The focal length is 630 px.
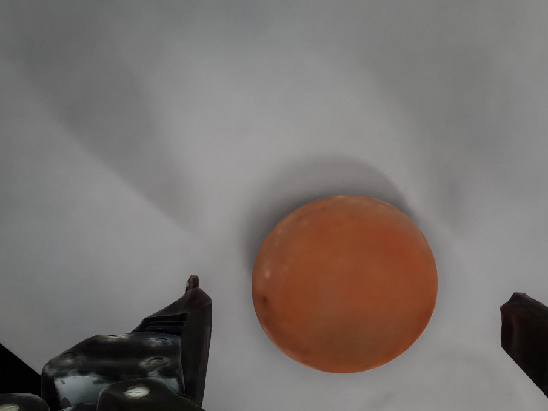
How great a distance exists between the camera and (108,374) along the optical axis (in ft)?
0.370

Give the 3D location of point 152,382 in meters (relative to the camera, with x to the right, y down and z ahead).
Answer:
(-0.020, 0.030, 0.106)

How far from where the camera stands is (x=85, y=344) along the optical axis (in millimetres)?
125

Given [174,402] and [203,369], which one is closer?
[174,402]

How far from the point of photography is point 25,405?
98 millimetres

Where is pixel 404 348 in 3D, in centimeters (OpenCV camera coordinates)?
(4.1, 4.5, 20.0)

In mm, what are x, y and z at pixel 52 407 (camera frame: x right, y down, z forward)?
(-40, 37, 114)

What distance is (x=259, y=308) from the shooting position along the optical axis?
199 mm

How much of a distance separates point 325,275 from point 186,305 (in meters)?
0.045

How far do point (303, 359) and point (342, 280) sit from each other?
3.1 centimetres

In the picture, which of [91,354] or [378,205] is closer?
[91,354]

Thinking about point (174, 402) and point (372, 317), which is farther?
point (372, 317)

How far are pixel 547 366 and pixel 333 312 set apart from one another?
59 mm

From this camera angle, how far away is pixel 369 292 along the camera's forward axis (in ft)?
0.613

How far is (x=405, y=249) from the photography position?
19.1 centimetres

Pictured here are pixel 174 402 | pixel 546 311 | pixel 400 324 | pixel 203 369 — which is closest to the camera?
pixel 174 402

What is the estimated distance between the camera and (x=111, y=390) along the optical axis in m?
0.101

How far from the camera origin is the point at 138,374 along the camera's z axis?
113 mm

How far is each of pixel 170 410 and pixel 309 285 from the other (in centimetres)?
9.7

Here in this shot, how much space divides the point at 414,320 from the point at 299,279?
3.8 centimetres

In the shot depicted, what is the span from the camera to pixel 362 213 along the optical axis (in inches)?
7.57

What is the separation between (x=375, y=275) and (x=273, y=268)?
0.031 metres

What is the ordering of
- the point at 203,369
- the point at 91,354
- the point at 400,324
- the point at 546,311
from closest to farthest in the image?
the point at 91,354
the point at 203,369
the point at 546,311
the point at 400,324
